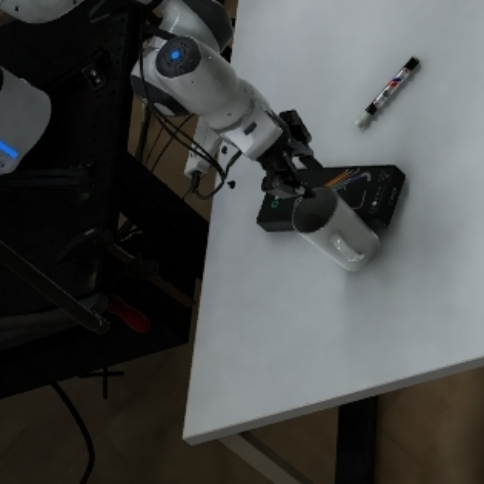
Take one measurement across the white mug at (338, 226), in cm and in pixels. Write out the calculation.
Physical size: about 7.8 cm
Edge pixels: (318, 247), (354, 211)
Size in pixels = sqrt((354 - 318)^2 + (247 - 211)^2) = 51 px
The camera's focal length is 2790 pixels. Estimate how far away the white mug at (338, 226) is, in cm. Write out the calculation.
Depth = focal length * physical size / size in pixels = 2790 * 7.8 / 51 = 426.7 cm
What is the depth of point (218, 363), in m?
4.332
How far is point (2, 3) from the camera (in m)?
3.995
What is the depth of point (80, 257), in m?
4.395
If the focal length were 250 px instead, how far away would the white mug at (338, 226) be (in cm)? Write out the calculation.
Depth = focal length * physical size / size in pixels = 250 * 7.8 / 51 = 38.2 cm
